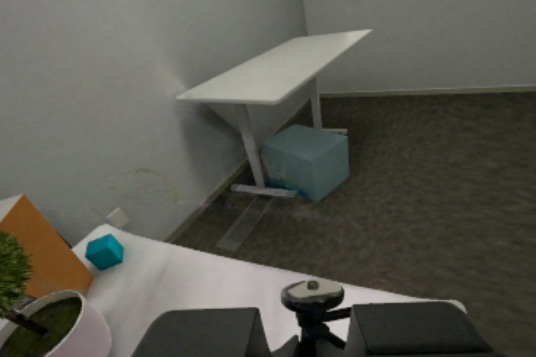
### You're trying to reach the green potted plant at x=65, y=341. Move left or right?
left

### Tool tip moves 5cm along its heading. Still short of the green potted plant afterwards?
yes

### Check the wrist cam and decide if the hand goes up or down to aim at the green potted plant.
down

